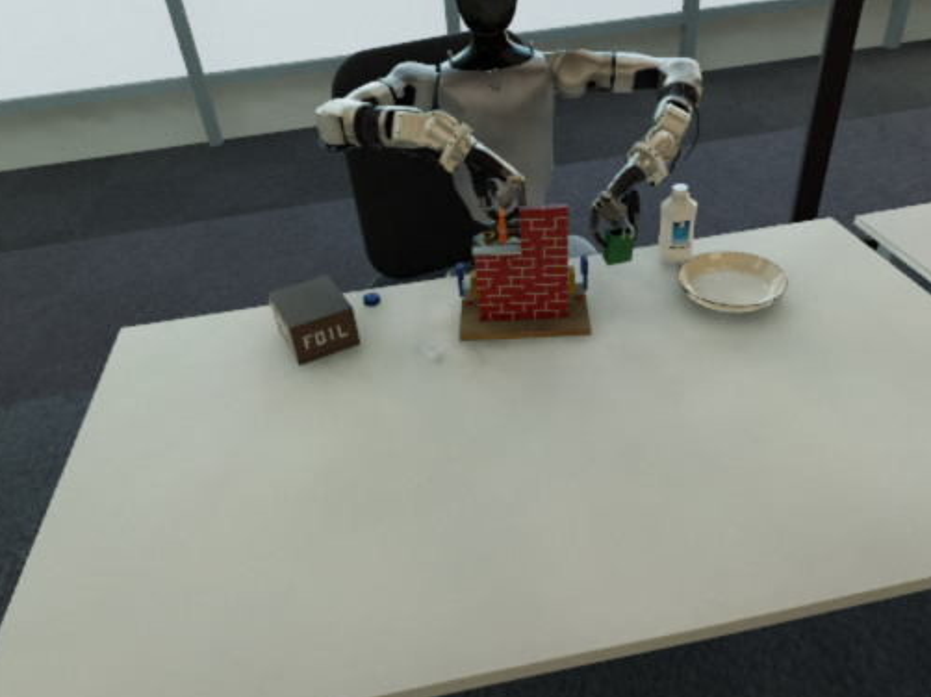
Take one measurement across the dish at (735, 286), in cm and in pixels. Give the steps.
True span ≈ 18.1 cm
Opposite edges: (679, 280), (787, 280)
Span in pixels = 787 − 679 = 108 px
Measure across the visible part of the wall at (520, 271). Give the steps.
True span ≈ 22.4 cm
Opposite edges: (456, 275), (587, 268)
Span in pixels = √((587 − 456)² + (275 − 268)²) = 131 px
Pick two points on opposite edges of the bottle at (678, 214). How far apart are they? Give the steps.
True span ≈ 14.7 cm
Opposite edges: (675, 262), (680, 183)
Span in pixels = √((680 − 675)² + (262 − 183)²) = 79 px
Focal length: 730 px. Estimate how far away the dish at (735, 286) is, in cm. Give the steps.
Distance = focal length × true span ÷ span in pixels = 730 × 18.1 ÷ 108 = 122.3 cm
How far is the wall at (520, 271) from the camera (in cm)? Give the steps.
Distance = focal length × true span ÷ span in pixels = 730 × 22.4 ÷ 131 = 124.8 cm
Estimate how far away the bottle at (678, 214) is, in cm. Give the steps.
Distance = focal length × true span ÷ span in pixels = 730 × 14.7 ÷ 79 = 135.8 cm
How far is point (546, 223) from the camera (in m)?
1.14
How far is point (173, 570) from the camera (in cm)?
89.7
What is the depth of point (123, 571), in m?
0.90
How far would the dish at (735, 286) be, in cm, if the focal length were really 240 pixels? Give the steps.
Distance = focal length × true span ÷ span in pixels = 240 × 18.1 ÷ 108 = 40.2 cm
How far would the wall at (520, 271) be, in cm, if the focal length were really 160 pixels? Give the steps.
Distance = focal length × true span ÷ span in pixels = 160 × 22.4 ÷ 131 = 27.4 cm
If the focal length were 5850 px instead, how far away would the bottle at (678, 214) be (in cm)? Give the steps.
Distance = focal length × true span ÷ span in pixels = 5850 × 14.7 ÷ 79 = 1088.5 cm
